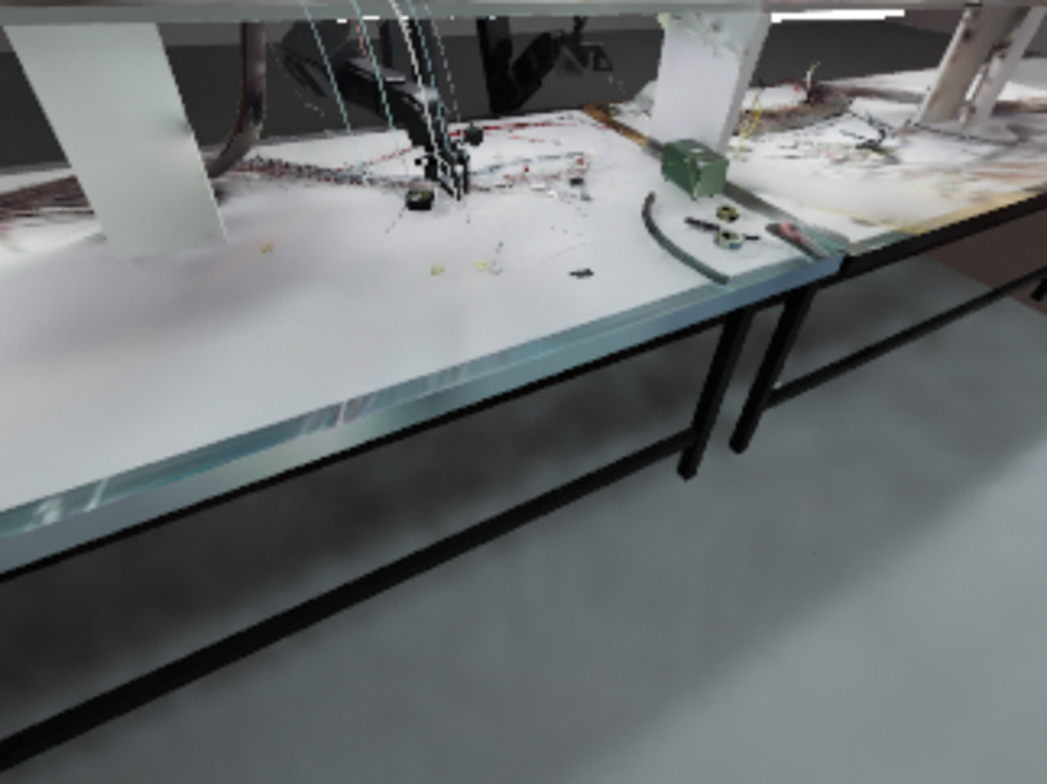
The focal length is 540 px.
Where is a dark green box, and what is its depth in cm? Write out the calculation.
Pixel: (692, 176)
Opposite edges: (662, 170), (728, 170)
Apparent span = 728 - 662 = 66 px
Actual span ~ 14.7 cm
Depth = focal length * actual span / apparent span = 540 * 14.7 / 66 = 120.3 cm
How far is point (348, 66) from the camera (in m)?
1.030
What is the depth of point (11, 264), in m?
0.817
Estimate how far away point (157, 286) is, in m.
0.797
